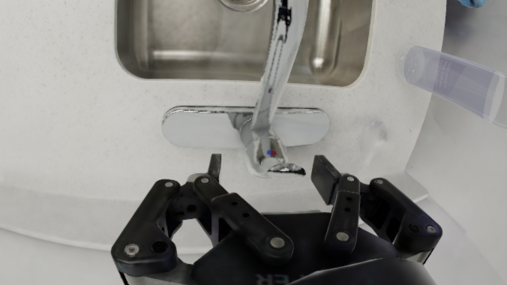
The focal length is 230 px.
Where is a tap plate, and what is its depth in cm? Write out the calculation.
Location: (214, 129)
Edge pixels: (161, 127), (240, 127)
Size in pixels = 240 - 161 = 79 px
True size ≈ 10.6 cm
Depth = focal length × true size / size in pixels = 230 × 10.6 / 79 = 30.9 cm
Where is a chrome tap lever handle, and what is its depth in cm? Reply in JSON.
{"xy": [259, 154], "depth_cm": 22.3}
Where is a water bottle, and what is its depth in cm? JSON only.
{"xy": [454, 71], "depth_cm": 20.0}
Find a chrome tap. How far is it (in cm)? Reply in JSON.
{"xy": [291, 23], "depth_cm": 14.2}
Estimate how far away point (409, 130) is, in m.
0.397
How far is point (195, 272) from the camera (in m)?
0.062
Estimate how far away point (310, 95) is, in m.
0.321
